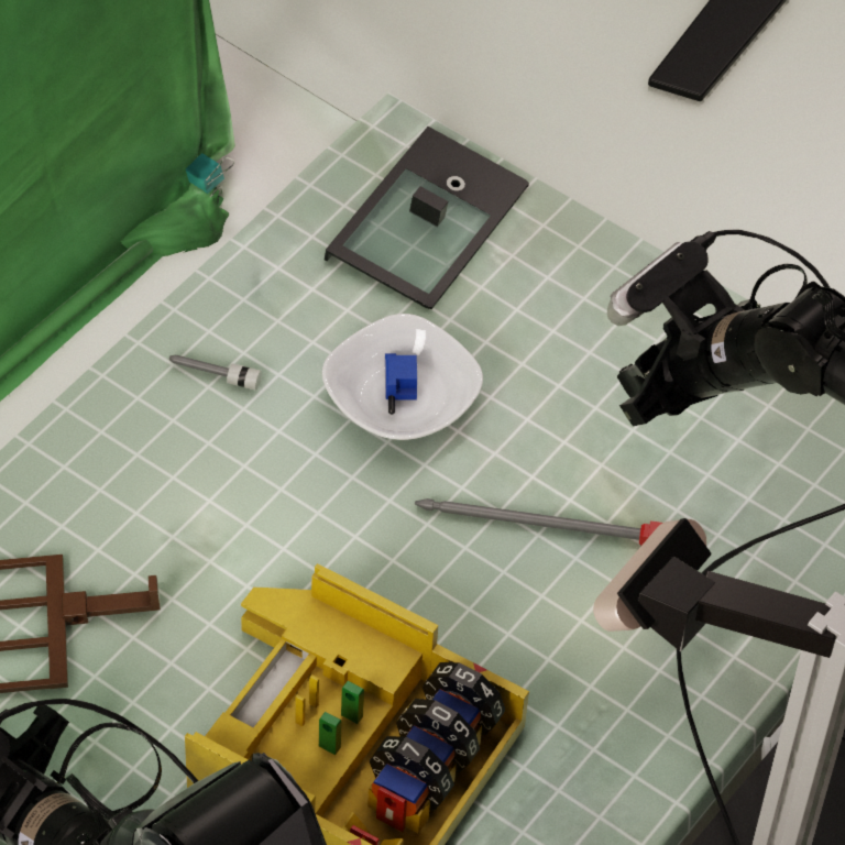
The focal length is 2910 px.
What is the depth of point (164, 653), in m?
2.343
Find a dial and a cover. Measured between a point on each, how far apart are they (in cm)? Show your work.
Dial: at (450, 680), depth: about 226.3 cm
Cover: at (420, 239), depth: about 262.2 cm
Difference across the image: about 36.8 cm
Depth difference = 262.2 - 226.3 = 35.9 cm
Total distance = sqrt(difference across the image^2 + depth difference^2) = sqrt(36.8^2 + 35.9^2) = 51.4 cm
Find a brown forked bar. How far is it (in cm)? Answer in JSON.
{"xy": [57, 600], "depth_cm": 235.6}
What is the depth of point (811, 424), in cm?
252.9
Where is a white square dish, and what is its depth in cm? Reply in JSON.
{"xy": [457, 390], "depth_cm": 250.8}
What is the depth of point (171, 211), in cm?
261.2
